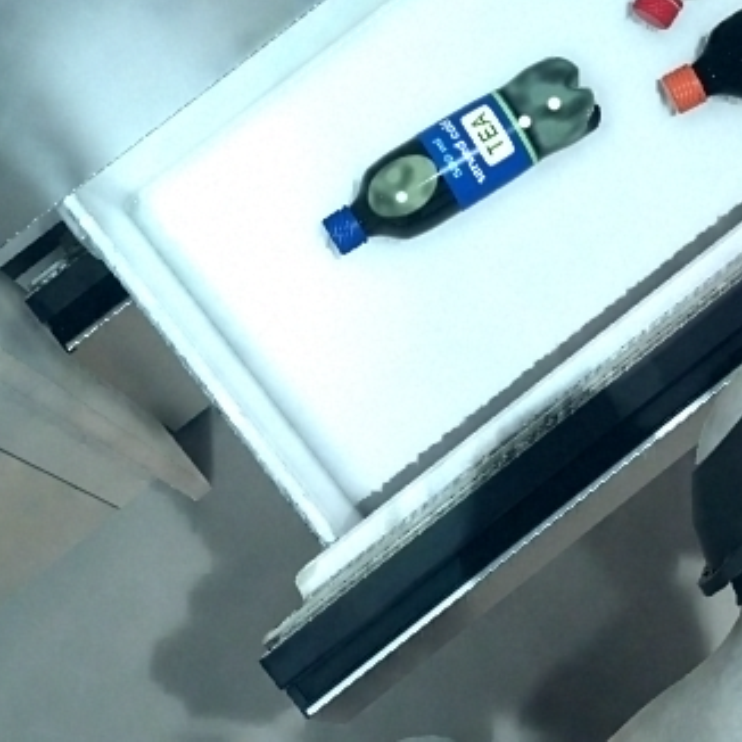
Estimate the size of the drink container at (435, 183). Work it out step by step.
Actual size ~ 18.1 cm
Edges: (357, 222), (582, 86)
Apparent size = sqrt((582 - 357)**2 + (222 - 86)**2) = 263 px
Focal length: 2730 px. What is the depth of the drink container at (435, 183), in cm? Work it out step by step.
Distance from the camera = focal length * actual size / apparent size = 2730 * 18.1 / 263 = 187.9 cm
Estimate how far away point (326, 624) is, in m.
1.66
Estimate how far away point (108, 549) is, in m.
2.49
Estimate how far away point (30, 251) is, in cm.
200.1
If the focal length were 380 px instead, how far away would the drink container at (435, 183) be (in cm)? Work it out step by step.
Distance from the camera = focal length * actual size / apparent size = 380 * 18.1 / 263 = 26.2 cm
